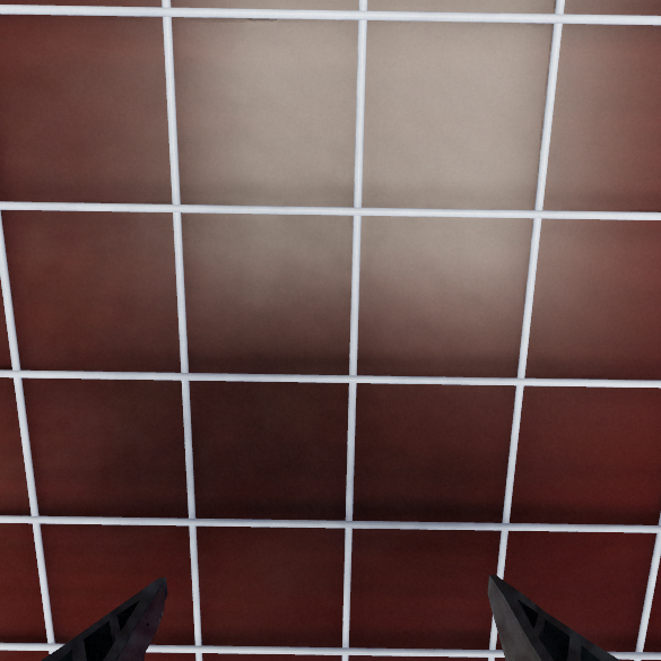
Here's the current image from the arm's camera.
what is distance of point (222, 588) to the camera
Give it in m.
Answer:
0.238
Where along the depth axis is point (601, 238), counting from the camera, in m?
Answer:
0.197
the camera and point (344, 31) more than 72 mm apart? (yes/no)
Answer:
Yes
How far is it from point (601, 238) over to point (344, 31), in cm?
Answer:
9.1
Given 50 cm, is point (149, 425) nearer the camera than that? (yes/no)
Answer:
Yes
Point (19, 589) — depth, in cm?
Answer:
23.8
